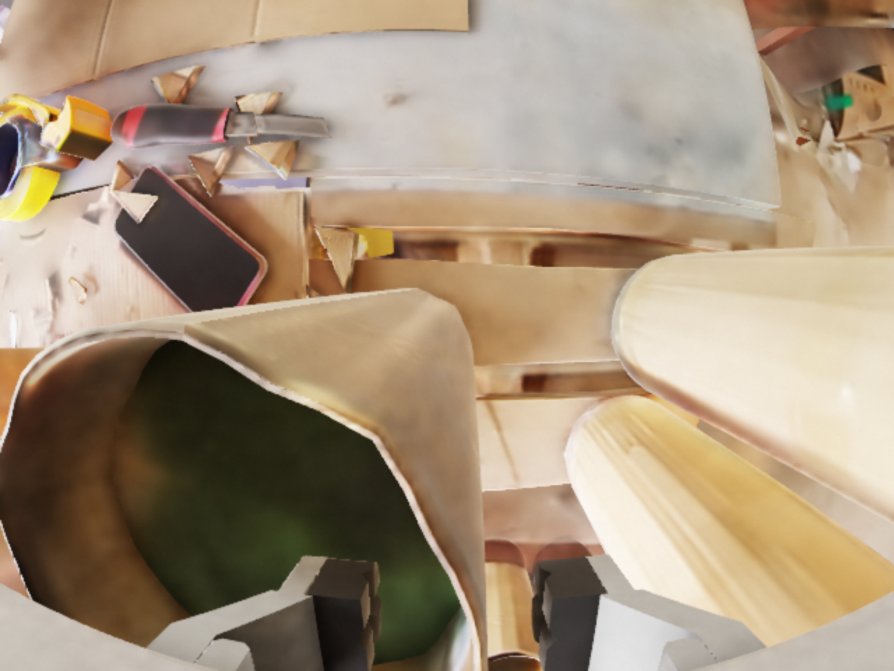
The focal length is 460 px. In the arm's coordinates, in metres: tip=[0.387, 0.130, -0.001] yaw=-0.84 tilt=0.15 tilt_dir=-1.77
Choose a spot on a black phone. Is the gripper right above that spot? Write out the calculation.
Black phone: pixel (210, 273)
Spot straight below the gripper: (448, 533)
Error right in the image ≈ -0.181 m
Error up in the image ≈ 0.075 m
Image right, in the arm's axes = (cos(yaw), sin(yaw)) = (cos(-0.84), sin(-0.84)) = (0.667, -0.745)
Image up, in the arm's axes = (-sin(yaw), cos(yaw)) = (0.745, 0.667)
Move = error right × image right + error up × image up = -0.181 × (0.667, -0.745) + 0.075 × (0.745, 0.667) = (-0.065, 0.185) m
Target = tip + move = (0.387, 0.130) + (-0.065, 0.185) = (0.322, 0.315) m
Distance to move = √((-0.065)² + 0.185²) = 0.196 m
Lined up (within 0.02 m)? 0.196 ≥ 0.02, so no
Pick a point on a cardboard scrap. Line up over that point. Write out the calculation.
Cardboard scrap: pixel (333, 236)
Spot straight below the gripper: (448, 533)
Error right in the image ≈ -0.073 m
Error up in the image ≈ 0.101 m
Image right, in the arm's axes = (cos(yaw), sin(yaw)) = (cos(-0.84), sin(-0.84)) = (0.667, -0.745)
Image up, in the arm's axes = (-sin(yaw), cos(yaw)) = (0.745, 0.667)
Move = error right × image right + error up × image up = -0.073 × (0.667, -0.745) + 0.101 × (0.745, 0.667) = (0.027, 0.122) m
Target = tip + move = (0.387, 0.130) + (0.027, 0.122) = (0.414, 0.252) m
Distance to move = √(0.027² + 0.122²) = 0.125 m
Lined up already (within 0.02 m)? 0.125 ≥ 0.02, so no
